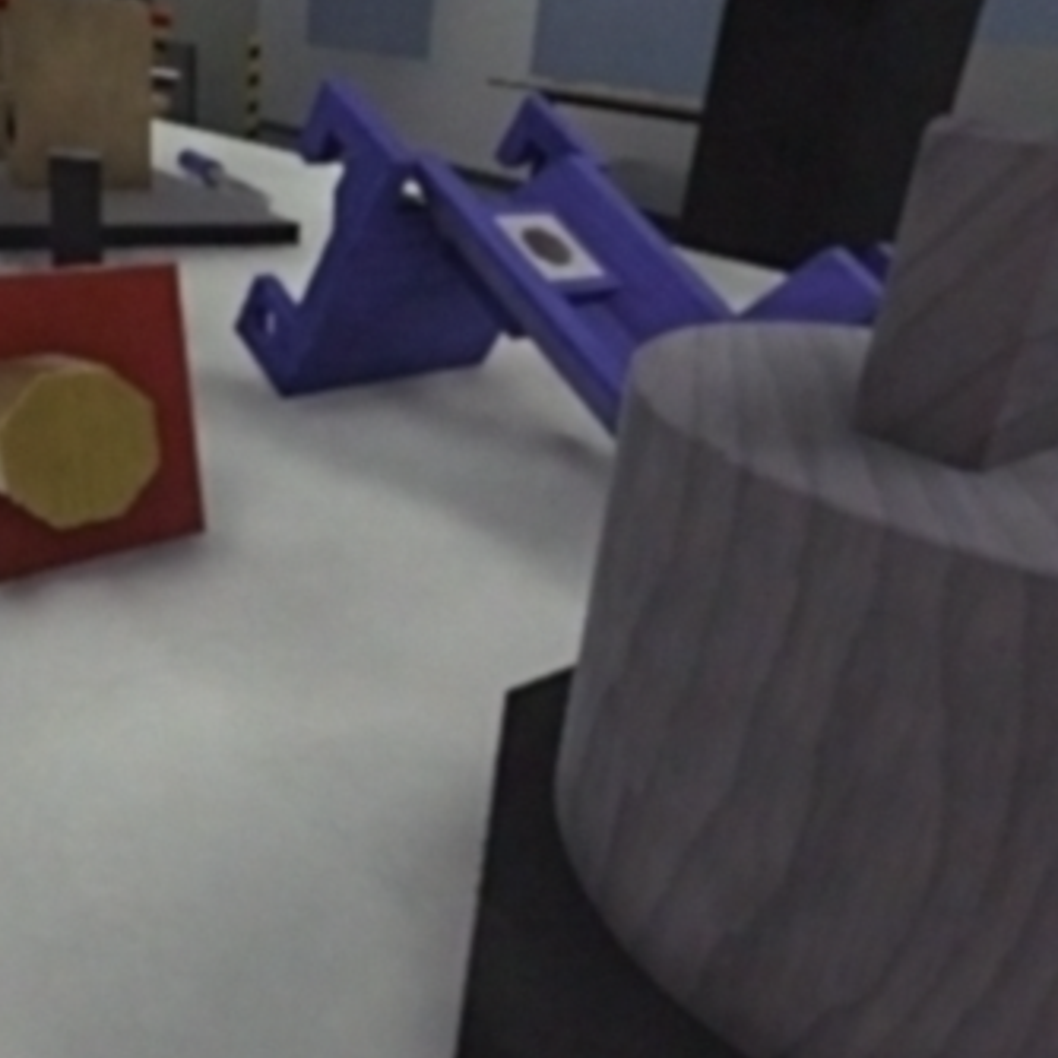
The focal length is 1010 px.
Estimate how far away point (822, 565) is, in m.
0.061
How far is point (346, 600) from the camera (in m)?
0.170
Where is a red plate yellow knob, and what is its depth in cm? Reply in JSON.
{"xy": [61, 473], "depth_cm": 14.2}
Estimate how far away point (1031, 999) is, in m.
0.063
